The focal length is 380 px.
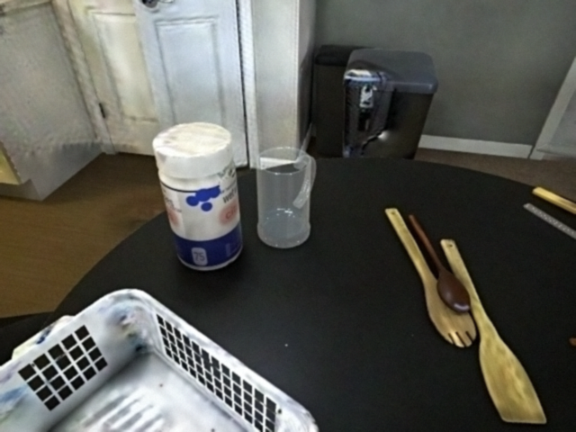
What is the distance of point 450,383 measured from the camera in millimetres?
462

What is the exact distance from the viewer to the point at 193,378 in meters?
0.45

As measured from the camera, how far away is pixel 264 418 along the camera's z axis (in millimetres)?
376

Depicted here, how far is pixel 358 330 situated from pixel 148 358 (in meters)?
0.28

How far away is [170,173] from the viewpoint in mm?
502

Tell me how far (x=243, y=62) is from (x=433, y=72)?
0.91 metres

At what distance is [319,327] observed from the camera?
1.725 feet

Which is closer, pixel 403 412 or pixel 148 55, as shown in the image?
pixel 403 412

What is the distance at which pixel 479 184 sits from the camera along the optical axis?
2.670 ft

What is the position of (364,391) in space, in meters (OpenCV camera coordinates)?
(0.091, 0.210, 0.455)

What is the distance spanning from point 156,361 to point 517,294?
52.7cm

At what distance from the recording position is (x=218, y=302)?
558 mm

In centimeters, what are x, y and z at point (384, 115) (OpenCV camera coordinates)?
(43.4, -45.0, 169.8)

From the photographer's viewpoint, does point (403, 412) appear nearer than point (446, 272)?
Yes

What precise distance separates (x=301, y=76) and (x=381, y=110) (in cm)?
55.5

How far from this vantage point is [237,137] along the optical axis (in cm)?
215.0

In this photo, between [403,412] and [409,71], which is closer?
[403,412]
